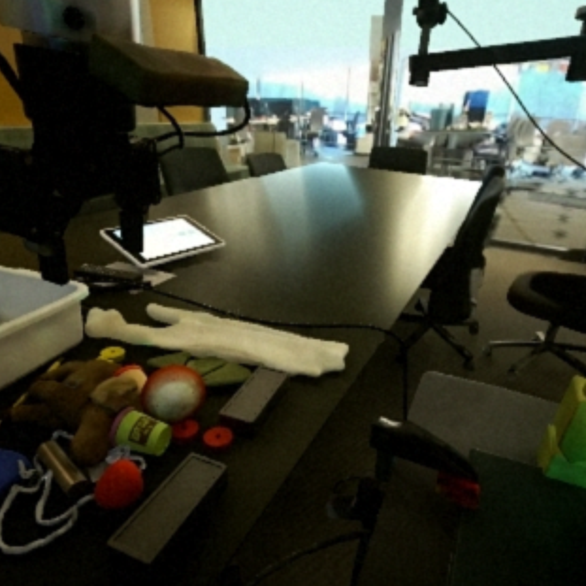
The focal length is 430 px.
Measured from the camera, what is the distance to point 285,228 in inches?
60.00

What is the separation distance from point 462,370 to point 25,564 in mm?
1955

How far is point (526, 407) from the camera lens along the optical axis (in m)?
0.44

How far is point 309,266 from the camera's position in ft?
3.83

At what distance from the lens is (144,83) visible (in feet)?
0.84

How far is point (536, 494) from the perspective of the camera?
323 millimetres

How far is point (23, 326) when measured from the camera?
2.041ft

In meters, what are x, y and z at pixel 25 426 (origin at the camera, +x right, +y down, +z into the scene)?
(-0.345, 0.178, 0.567)

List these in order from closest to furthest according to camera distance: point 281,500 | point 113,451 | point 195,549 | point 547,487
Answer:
1. point 547,487
2. point 195,549
3. point 113,451
4. point 281,500

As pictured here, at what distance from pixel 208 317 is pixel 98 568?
0.47 metres

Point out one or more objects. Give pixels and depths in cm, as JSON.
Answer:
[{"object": "brown plush toy", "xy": [93, 389], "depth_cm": 54.3}, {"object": "red toy strawberry", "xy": [112, 487], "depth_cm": 42.8}, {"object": "grey block", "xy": [264, 396], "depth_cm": 58.3}]

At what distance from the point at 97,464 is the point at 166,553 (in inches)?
6.23

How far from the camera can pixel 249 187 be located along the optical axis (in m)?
2.26

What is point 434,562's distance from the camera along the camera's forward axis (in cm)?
28.2

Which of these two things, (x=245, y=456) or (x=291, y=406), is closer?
(x=245, y=456)

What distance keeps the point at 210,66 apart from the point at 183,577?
428 mm

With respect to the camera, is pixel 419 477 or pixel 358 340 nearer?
pixel 419 477

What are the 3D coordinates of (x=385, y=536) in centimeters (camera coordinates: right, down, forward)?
(7.0, 18.4, 30.2)
